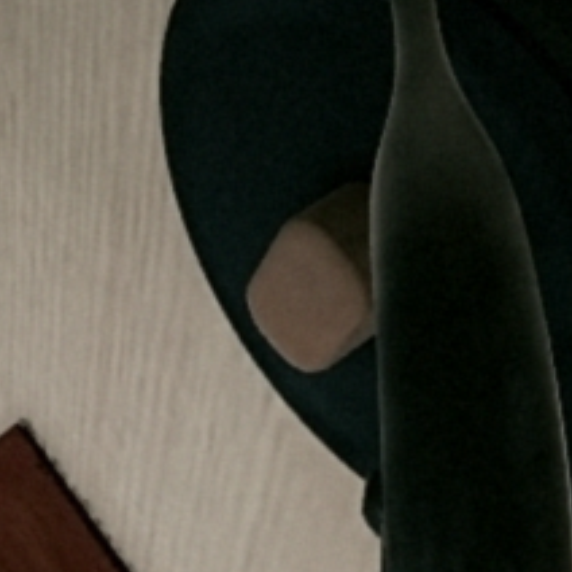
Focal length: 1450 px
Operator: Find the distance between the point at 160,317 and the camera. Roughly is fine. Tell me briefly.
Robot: I'd estimate 13 inches.
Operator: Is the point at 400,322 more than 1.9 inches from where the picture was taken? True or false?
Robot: True.
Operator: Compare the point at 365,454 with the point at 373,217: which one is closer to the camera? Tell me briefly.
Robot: The point at 373,217 is closer.
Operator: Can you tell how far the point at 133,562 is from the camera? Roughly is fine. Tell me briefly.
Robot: Approximately 16 inches.
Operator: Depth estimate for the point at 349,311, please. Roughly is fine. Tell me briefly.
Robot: The depth is 6 inches.
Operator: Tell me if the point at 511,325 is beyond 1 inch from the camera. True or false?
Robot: True.
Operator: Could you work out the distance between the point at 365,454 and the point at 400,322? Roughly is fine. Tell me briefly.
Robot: Roughly 4 inches.
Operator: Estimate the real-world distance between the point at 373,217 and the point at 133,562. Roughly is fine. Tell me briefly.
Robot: Roughly 13 inches in a straight line.
